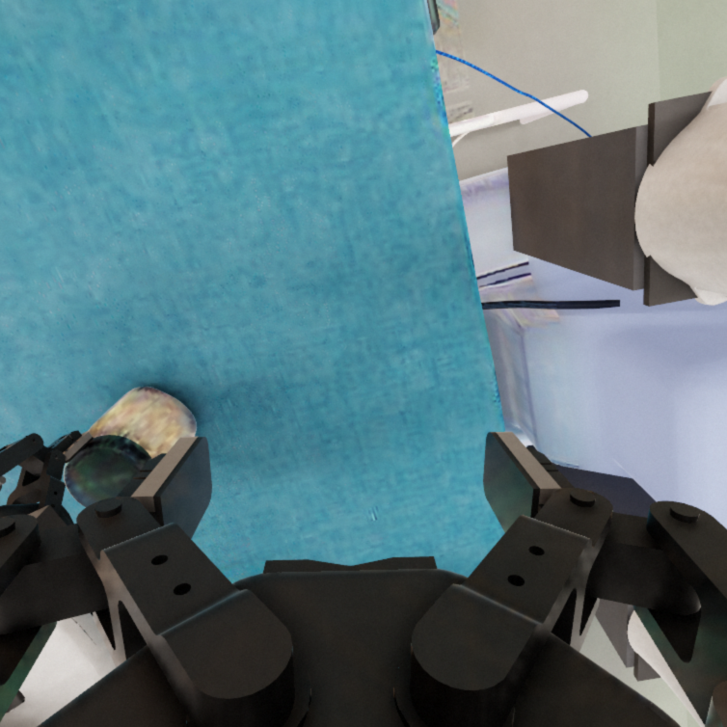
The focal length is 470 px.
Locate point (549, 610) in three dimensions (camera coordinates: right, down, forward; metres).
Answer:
(0.026, 0.034, 0.066)

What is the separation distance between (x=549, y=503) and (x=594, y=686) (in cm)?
4.3

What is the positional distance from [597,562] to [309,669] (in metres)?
0.066

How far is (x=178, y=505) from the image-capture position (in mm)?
118

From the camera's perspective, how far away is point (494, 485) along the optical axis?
0.139m

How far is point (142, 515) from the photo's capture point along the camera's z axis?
9.7 centimetres

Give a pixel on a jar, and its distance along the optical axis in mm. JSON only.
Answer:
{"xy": [162, 423], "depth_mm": 416}

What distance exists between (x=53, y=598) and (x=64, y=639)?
0.139m

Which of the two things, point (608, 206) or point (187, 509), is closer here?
point (187, 509)

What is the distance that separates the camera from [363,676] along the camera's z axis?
63 mm

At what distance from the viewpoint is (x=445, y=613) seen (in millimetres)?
62

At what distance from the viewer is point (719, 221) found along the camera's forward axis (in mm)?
340

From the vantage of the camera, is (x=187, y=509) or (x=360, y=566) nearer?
(x=360, y=566)

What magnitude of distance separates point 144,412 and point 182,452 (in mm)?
318

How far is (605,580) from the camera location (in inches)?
3.91

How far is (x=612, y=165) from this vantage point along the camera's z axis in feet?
1.439

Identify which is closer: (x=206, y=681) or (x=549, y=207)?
(x=206, y=681)

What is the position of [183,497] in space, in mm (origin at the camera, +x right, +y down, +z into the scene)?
(-46, 35, 122)
